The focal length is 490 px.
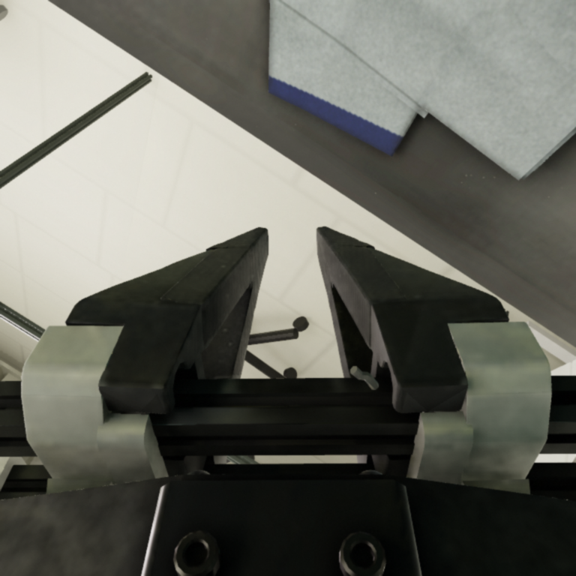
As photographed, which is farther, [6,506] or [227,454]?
[227,454]

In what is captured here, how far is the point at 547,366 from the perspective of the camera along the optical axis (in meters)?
0.079

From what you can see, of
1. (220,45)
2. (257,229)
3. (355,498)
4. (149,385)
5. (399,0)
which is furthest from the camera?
(220,45)

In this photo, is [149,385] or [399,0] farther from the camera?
[399,0]

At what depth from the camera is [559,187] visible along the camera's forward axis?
1.106ft

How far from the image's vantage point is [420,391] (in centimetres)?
7.8

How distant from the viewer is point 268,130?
15.87 inches

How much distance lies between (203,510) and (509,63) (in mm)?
308

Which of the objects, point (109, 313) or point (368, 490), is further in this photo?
point (109, 313)

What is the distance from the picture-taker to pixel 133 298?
0.095 metres

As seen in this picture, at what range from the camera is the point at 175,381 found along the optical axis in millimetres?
91

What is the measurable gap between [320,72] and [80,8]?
21.3 cm

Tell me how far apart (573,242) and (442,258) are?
0.323 feet

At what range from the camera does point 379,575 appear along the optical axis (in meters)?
0.044

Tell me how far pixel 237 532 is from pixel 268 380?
0.041m

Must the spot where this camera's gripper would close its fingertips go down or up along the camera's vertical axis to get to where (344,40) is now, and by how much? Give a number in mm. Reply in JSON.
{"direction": "up", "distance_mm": 147}

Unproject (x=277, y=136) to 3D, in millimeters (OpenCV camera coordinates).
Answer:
(-8, -126, 404)

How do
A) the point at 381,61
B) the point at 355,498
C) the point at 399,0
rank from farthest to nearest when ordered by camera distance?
1. the point at 381,61
2. the point at 399,0
3. the point at 355,498

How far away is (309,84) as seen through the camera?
35.5cm

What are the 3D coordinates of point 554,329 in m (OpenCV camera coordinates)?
(0.233, 0.036, 0.424)

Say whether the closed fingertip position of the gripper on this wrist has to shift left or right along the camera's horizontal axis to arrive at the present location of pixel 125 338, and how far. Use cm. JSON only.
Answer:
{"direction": "left", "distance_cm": 3.0}

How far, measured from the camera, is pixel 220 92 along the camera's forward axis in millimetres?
397

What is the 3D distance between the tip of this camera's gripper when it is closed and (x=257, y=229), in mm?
14

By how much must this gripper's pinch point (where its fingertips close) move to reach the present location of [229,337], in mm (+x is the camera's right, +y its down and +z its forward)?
(-18, 32, -30)

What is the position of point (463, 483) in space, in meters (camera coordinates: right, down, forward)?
(0.031, 0.035, 0.086)

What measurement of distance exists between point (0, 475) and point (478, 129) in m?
0.312

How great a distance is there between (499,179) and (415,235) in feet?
0.281
